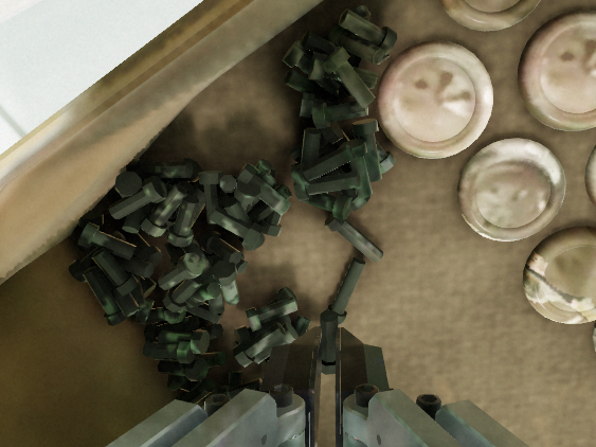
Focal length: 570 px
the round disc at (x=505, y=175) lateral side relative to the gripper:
right
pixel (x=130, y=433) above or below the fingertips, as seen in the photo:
below
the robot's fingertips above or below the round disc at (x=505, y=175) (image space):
below
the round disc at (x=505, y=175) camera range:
218mm
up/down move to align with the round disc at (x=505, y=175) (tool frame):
up 51mm
